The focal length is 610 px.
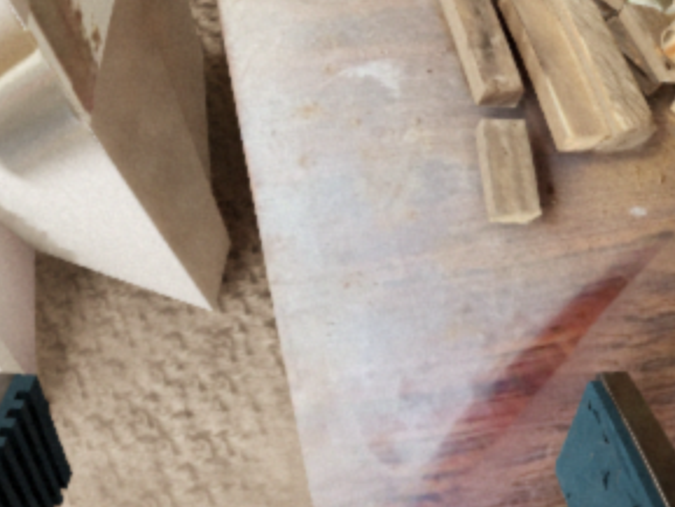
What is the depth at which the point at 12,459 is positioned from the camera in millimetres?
75

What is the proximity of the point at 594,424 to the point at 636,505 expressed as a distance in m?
0.017

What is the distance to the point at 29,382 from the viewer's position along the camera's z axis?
0.085 m

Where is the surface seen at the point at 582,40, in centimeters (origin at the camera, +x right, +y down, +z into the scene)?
(12.0, -10.5, 26.8)

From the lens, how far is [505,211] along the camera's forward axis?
0.248m

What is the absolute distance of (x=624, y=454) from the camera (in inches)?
3.07

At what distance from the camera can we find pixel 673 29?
0.831ft

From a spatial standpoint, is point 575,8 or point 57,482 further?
point 575,8

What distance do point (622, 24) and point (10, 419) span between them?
12.90 inches

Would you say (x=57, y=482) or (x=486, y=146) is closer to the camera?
(x=57, y=482)

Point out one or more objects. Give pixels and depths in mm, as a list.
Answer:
- wooden block [498,164]: 255 mm

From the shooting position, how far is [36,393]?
0.085 m

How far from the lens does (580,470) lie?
91 mm

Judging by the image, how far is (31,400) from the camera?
8.4cm

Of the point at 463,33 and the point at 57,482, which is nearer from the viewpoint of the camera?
the point at 57,482

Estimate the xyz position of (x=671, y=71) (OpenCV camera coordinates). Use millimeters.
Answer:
(168, -94, 265)

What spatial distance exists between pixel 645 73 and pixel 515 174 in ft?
0.346
